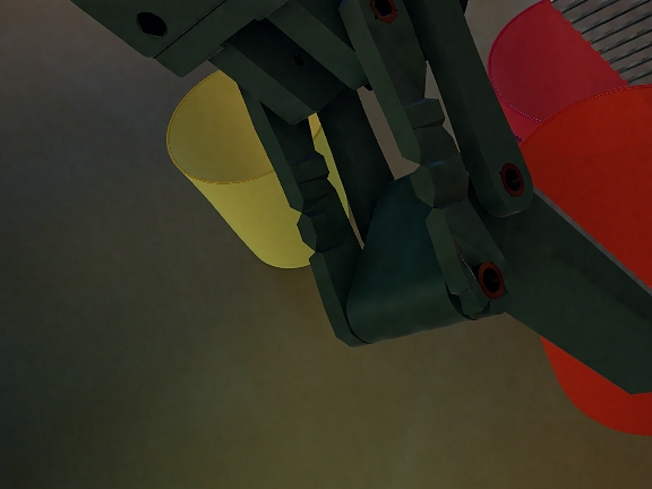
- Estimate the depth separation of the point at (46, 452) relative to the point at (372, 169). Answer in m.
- 0.250 metres.
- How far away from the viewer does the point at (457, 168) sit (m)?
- 0.140 metres.
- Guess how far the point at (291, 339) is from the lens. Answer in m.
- 0.420 metres.
